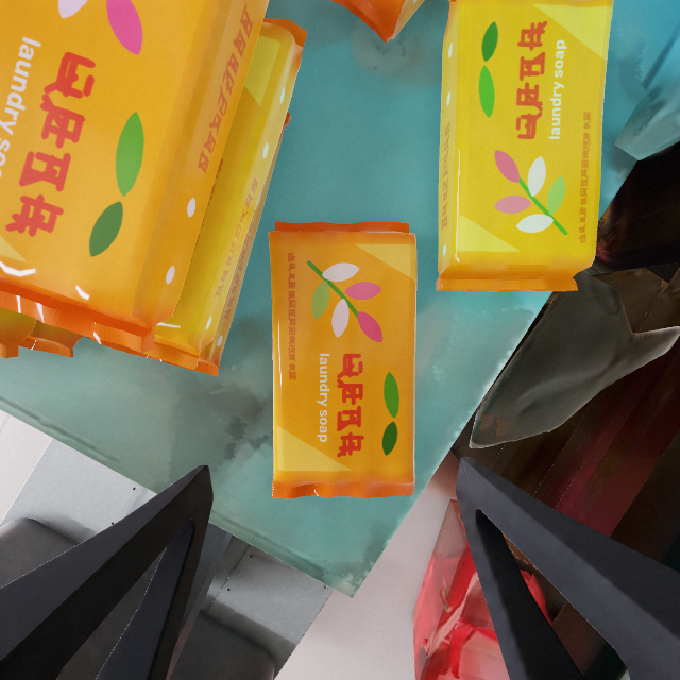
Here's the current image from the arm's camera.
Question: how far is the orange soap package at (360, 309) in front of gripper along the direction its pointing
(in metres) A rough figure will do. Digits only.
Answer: 0.06

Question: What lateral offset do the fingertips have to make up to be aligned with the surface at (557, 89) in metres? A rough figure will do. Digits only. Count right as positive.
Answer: 0.09

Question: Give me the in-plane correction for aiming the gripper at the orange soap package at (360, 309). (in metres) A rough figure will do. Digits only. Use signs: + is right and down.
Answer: (0.01, -0.04)

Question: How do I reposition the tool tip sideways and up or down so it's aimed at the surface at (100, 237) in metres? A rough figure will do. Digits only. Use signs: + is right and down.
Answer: (-0.06, -0.07)

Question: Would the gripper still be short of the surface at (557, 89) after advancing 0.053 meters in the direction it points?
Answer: Yes.

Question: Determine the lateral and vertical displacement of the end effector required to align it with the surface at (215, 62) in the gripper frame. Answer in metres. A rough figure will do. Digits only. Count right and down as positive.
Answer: (-0.03, -0.11)

